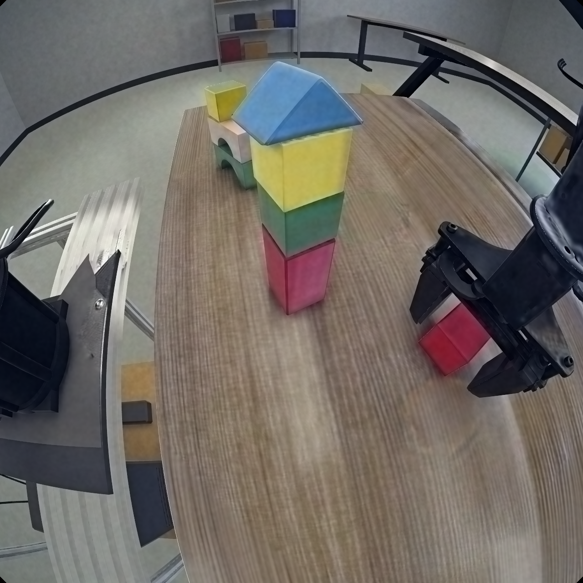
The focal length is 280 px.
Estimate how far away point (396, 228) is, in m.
0.227
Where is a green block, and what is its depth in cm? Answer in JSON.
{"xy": [312, 220], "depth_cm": 11.8}
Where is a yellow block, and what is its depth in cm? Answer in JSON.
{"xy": [315, 160], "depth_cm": 9.2}
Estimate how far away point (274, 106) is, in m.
0.076
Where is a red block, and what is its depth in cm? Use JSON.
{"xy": [306, 272], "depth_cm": 15.0}
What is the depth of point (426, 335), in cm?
16.1
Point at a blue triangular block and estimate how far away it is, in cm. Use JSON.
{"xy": [281, 117], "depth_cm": 7.4}
